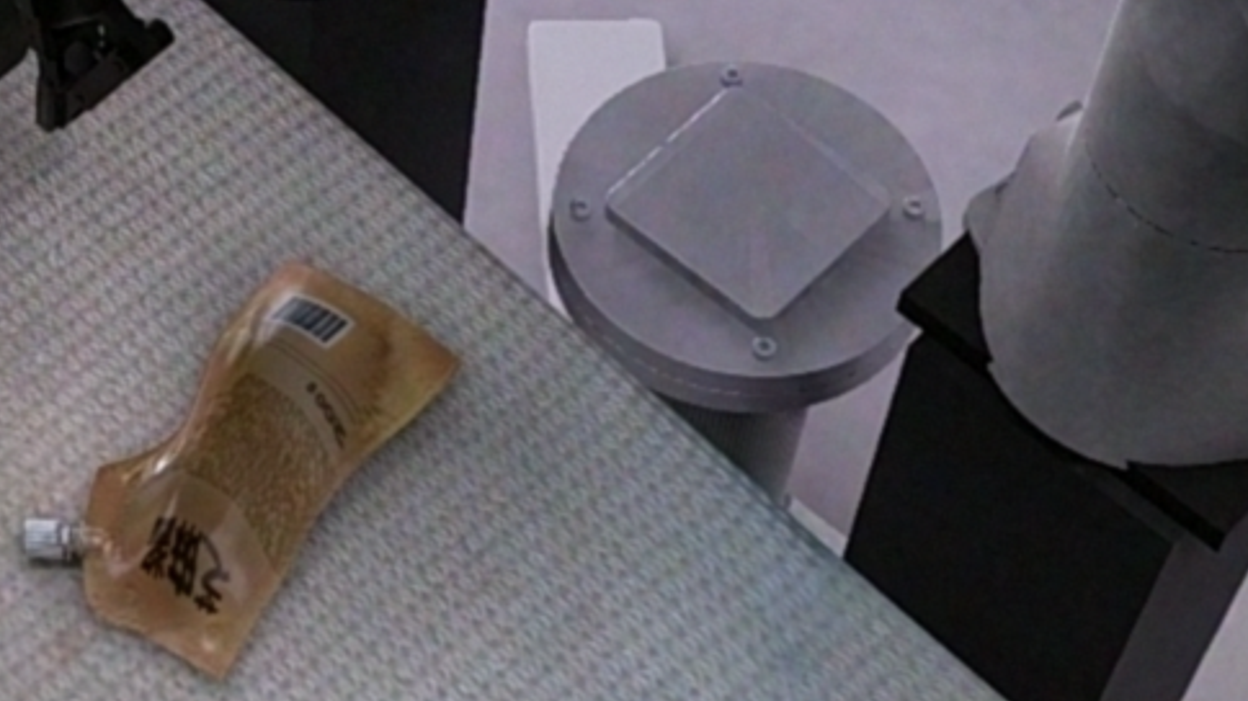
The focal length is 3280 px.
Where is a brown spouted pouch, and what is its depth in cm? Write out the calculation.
Pixel: (367, 369)
Edges: (121, 627), (371, 296)
Apparent span = sqrt((371 - 121)^2 + (627 - 296)^2) = 415 px
True span ≈ 18.3 cm
Depth = focal length * true span / apparent span = 3280 * 18.3 / 415 = 144.6 cm
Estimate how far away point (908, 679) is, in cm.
132.5
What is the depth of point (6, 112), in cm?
149.1
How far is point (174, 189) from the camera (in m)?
1.466
